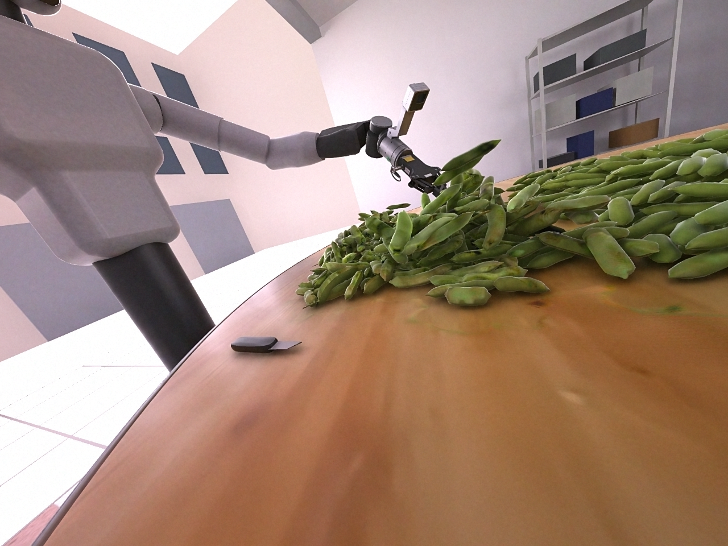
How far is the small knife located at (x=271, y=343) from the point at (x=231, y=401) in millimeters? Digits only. 44
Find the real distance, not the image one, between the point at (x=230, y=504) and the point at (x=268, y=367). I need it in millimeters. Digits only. 77
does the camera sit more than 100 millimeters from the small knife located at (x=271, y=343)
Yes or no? yes
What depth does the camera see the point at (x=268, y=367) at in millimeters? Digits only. 153
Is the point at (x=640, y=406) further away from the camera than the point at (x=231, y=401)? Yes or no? no
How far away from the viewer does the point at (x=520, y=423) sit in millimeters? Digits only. 77
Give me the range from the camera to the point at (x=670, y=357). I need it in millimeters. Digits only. 83
